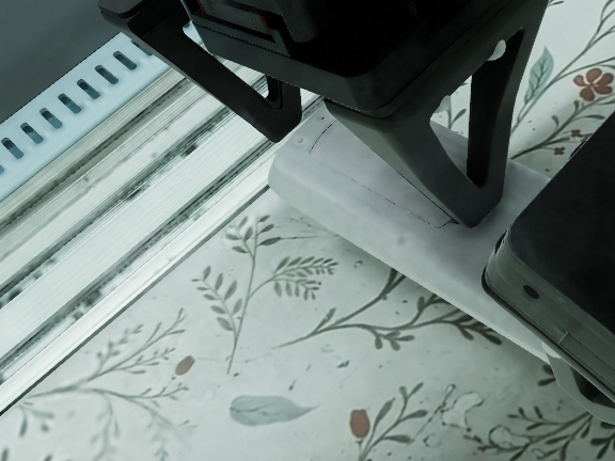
Q: From where this photo was taken, how far away is the surface at column 375, row 460? (Unit: centimetres) A rough figure will do.
A: 32cm
Q: please estimate depth for the surface at column 135, row 173
(Unit: centimetres) A rough figure will do.
A: 41cm
Q: Is the surface at column 85, row 282 less than 70cm away from where the picture was taken? Return a boolean.
A: true
Q: Tell me how far into the scene the surface at column 320, row 247 sits, measured from the camera. (Unit: centimetres) A rough figure will do.
A: 37cm
Q: What depth does the camera see the surface at column 296, row 336 at? (Unit: centimetres) A rough figure will do.
A: 35cm
